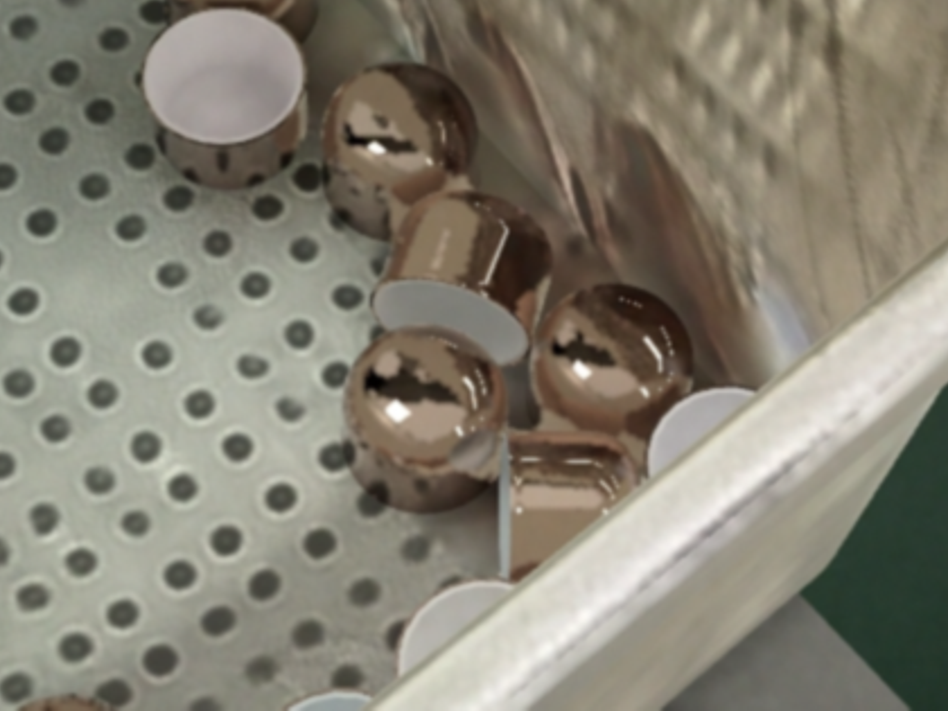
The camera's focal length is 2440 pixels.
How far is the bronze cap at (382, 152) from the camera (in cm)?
88.0
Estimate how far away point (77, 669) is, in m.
0.77
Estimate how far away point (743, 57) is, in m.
0.69
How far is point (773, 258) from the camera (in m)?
0.75
